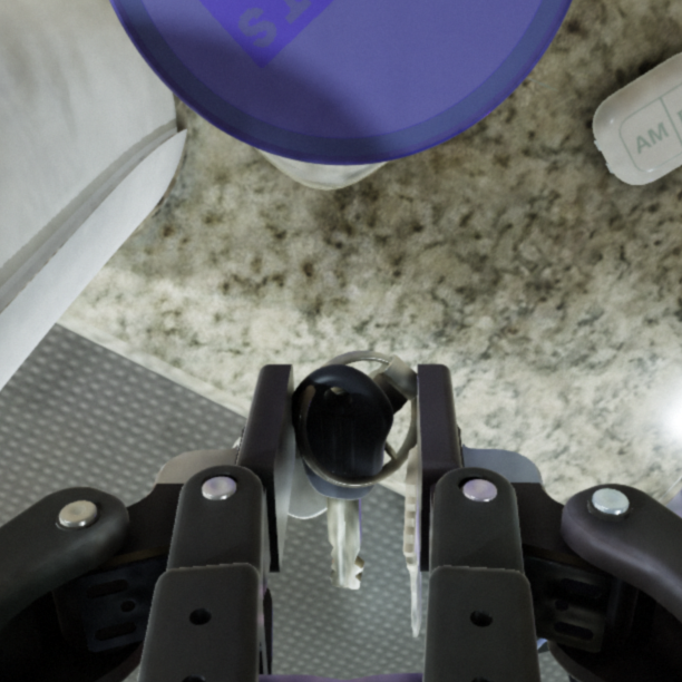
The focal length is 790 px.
Q: Farther one, the point at (147,399) or the white case near (669,130)?
A: point at (147,399)
Q: Work out how far the point at (408,125) is from the camera's viewpoint. (in cm) Just the number.
A: 19.5
Q: Identify the one closer to the camera: the point at (110,379) or the point at (372,33).
A: point at (372,33)
Q: what depth is the point at (105,458) at
(in cm) Just the number.
A: 161.7
Q: does the camera sit more than 20 centimeters from the point at (377,206)
A: yes
Q: Tell me the distance between the camera and the point at (448,374). (in cm) Just the number.
A: 15.1
Q: how far between the point at (110,379) and the white case near (669,130)
(in cm) Just the number.
A: 133.8
